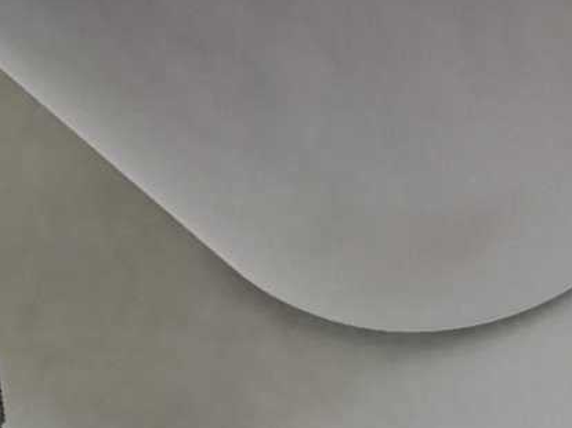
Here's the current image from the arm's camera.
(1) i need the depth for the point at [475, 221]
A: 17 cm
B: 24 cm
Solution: B
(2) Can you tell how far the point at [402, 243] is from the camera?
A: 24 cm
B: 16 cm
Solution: A
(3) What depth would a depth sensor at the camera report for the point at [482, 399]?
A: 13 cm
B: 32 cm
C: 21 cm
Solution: B
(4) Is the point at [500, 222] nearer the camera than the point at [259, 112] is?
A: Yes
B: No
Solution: B
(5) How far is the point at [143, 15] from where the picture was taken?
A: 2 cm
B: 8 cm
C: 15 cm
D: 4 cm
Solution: C
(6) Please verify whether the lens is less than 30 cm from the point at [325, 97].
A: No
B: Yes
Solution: B
